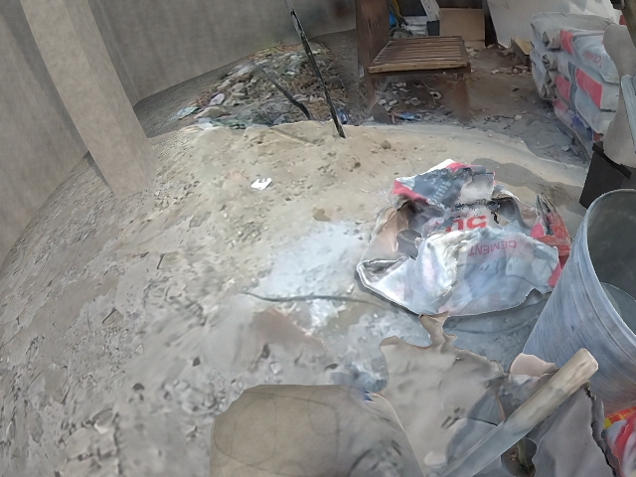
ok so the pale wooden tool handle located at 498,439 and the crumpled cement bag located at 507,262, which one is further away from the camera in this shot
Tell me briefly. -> the crumpled cement bag
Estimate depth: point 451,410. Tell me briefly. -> Depth: 37.3 cm.
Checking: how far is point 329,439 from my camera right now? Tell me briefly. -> Approximately 25.0 cm.
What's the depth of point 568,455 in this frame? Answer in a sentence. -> It's 18.8 cm away.
